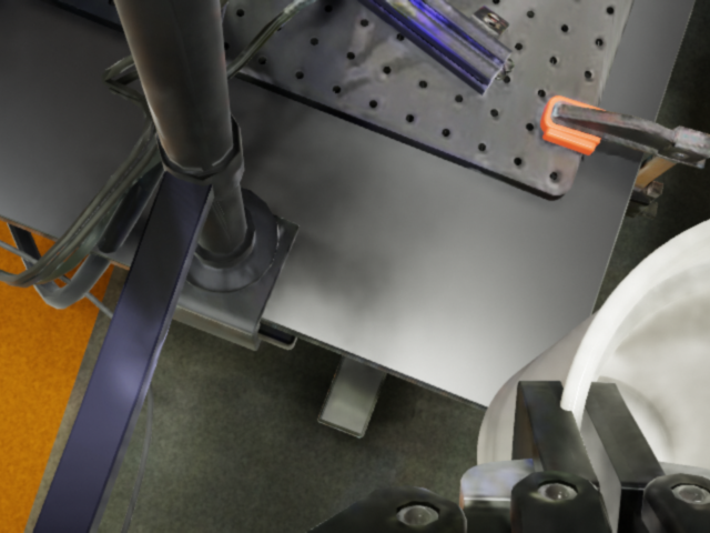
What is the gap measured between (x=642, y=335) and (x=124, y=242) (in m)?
0.422

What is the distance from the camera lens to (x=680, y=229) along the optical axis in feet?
5.065

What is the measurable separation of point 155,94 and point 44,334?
1.172 meters

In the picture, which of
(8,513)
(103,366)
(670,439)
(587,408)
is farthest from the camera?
(8,513)

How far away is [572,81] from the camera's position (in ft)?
2.060

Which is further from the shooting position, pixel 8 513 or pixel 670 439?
pixel 8 513

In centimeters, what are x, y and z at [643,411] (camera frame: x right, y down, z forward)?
(8.8, 4.4, 28.6)

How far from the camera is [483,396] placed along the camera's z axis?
59.0 centimetres

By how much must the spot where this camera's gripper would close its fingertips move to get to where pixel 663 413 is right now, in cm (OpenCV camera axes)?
(5.6, 1.5, 11.4)

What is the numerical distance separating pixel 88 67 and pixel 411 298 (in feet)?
0.832

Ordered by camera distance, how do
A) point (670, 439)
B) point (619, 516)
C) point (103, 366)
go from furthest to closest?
point (103, 366) → point (670, 439) → point (619, 516)

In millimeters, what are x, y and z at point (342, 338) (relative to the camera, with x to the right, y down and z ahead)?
(-8, 44, 590)

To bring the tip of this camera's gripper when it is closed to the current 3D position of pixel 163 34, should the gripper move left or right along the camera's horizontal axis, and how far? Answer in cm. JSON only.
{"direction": "left", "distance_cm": 9.1}

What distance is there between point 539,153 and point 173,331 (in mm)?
926

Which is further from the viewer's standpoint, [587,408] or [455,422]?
[455,422]

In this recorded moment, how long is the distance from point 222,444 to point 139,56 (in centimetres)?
116.5

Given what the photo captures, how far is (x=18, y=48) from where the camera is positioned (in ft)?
2.004

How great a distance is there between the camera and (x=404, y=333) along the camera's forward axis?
594 millimetres

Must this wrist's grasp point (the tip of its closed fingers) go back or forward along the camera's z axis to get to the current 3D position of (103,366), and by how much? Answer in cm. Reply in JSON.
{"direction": "forward", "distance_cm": 22.1}

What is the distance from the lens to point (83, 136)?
603 mm

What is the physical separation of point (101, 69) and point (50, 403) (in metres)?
0.895

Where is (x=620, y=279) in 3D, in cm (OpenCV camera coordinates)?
(42.8, 2.1, 151.6)

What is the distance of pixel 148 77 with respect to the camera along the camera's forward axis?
0.311m

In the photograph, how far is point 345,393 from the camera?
4.140 ft

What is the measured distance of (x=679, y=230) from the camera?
5.063 feet

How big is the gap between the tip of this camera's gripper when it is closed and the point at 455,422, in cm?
129.8

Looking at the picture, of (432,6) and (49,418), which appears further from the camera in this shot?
(49,418)
